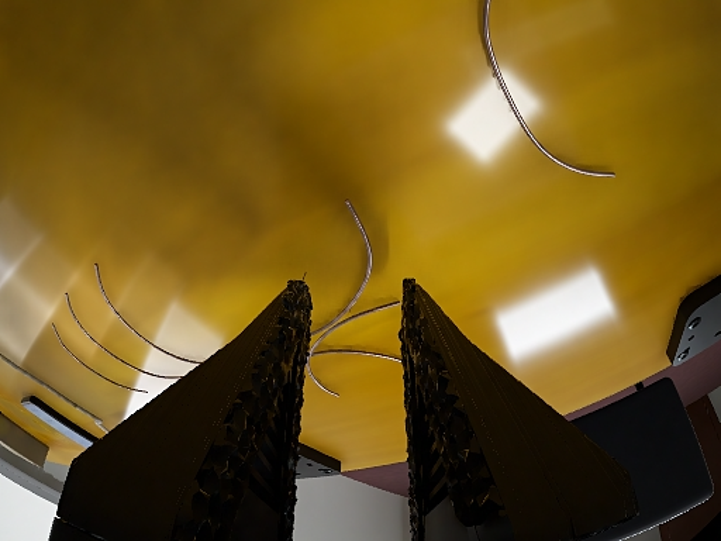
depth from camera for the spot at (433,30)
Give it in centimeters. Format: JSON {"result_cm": 6.7}
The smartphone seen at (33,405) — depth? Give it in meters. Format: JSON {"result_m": 0.249}
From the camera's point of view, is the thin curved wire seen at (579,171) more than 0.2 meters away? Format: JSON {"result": false}
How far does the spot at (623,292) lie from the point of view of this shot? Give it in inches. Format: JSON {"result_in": 4.9}
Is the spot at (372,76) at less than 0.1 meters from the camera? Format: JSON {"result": true}
